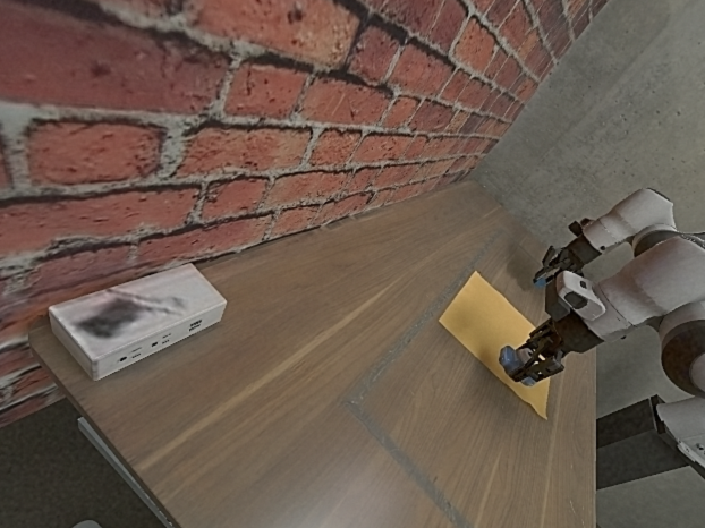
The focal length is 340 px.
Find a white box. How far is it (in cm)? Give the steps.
Location: (125, 325)
Edge pixels: (123, 283), (156, 352)
Apparent size = √((156 − 123)² + (352 − 283)²) = 76 px
Physical size ≈ 8.2 cm
Depth = focal length × physical size ÷ apparent size = 340 × 8.2 ÷ 76 = 36.7 cm
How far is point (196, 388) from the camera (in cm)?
38.0
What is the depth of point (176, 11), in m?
0.24
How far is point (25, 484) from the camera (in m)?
0.84
